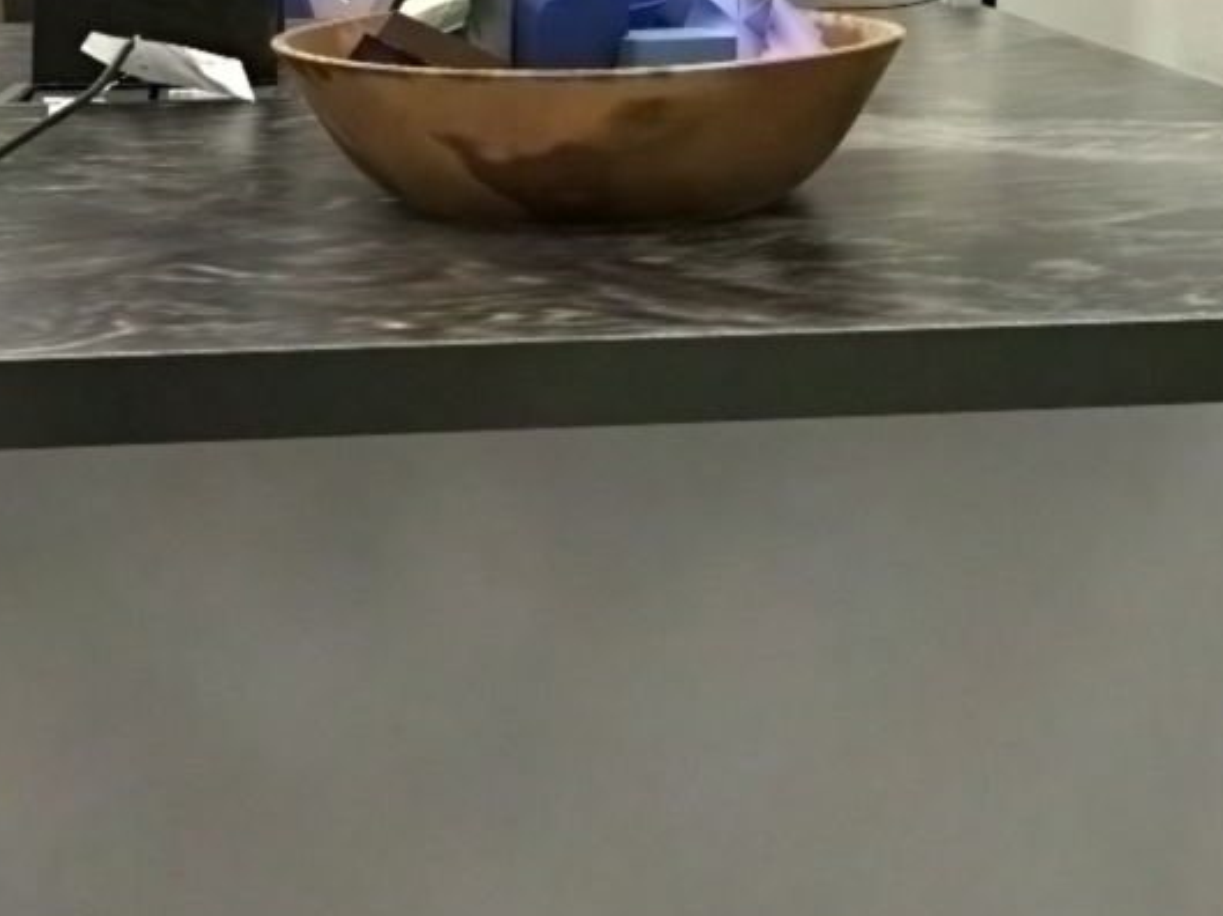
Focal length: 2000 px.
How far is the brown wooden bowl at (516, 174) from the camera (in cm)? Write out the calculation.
Real size: about 28.3 cm
Edges: (319, 120), (857, 117)
Apparent size = sqrt((857 - 319)^2 + (120 - 117)^2) = 538 px
Depth = focal length * real size / apparent size = 2000 * 28.3 / 538 = 105.2 cm
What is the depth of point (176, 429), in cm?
81.4
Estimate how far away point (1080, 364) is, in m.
0.85
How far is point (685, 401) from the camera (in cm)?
83.5
